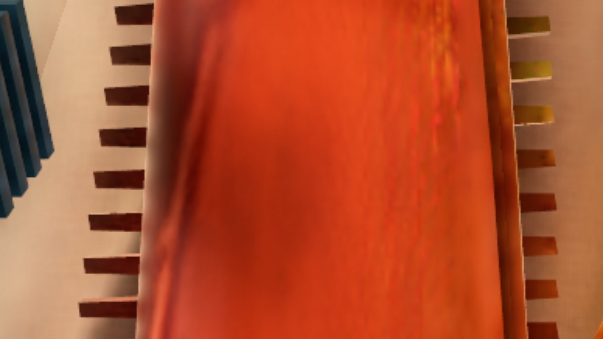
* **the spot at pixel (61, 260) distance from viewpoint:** 11.8 cm
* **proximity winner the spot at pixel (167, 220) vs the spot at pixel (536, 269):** the spot at pixel (167, 220)
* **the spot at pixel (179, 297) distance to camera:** 8.6 cm
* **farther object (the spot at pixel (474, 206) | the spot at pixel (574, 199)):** the spot at pixel (574, 199)
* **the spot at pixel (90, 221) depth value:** 10.3 cm
